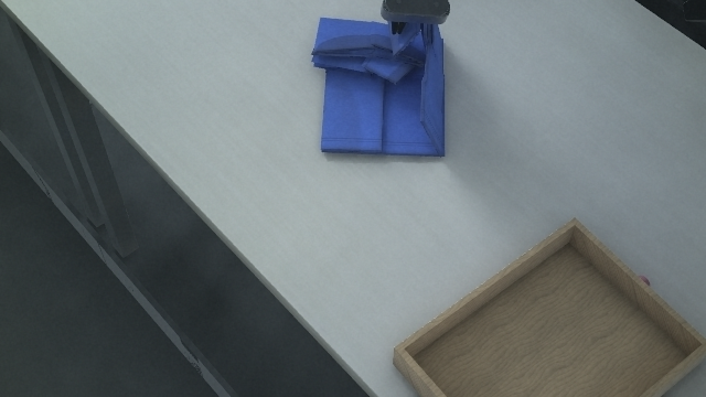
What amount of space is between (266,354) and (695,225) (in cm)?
97.3

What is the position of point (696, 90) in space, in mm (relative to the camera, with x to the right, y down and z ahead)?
(466, -146, 1362)

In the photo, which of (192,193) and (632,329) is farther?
(192,193)

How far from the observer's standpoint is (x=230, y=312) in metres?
2.015

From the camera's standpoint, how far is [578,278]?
3.915 ft

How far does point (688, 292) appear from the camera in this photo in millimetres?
1187

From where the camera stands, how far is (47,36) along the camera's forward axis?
141.9 centimetres

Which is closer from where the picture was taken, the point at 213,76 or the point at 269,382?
the point at 213,76

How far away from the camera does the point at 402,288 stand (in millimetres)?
1191

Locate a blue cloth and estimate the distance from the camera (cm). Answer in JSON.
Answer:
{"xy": [374, 104], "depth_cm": 133.7}

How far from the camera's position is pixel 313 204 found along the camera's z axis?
49.56 inches

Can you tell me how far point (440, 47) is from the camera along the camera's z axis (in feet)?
4.534

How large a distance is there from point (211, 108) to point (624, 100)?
0.557 meters

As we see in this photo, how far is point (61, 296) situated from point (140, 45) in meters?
0.806

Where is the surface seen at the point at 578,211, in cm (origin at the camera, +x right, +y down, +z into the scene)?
(28.2, 1.6, 125.3)

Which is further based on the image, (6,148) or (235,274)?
(6,148)

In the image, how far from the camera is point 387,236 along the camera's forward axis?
123.2 centimetres

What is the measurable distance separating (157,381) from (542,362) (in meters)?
1.008
